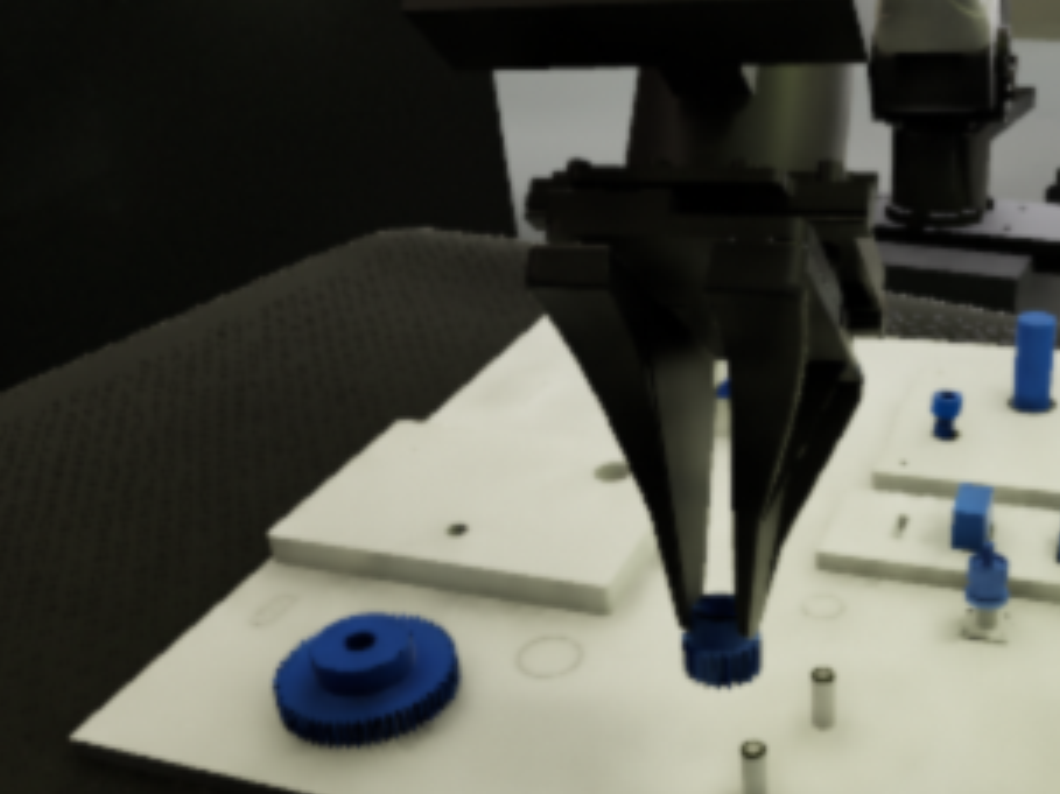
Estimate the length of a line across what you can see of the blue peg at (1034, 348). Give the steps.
True size ≈ 4.5 cm
Edges: (1031, 412), (1036, 311)
Size in the image = sqrt((1036 - 1031)^2 + (412 - 311)^2) = 101 px
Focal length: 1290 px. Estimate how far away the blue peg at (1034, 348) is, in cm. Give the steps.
Distance = focal length * true size / size in the image = 1290 * 4.5 / 101 = 57.5 cm
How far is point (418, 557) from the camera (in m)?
0.49
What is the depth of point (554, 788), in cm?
39.5
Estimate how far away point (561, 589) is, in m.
0.47
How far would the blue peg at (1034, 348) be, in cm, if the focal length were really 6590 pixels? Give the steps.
Distance = focal length * true size / size in the image = 6590 * 4.5 / 101 = 293.6 cm
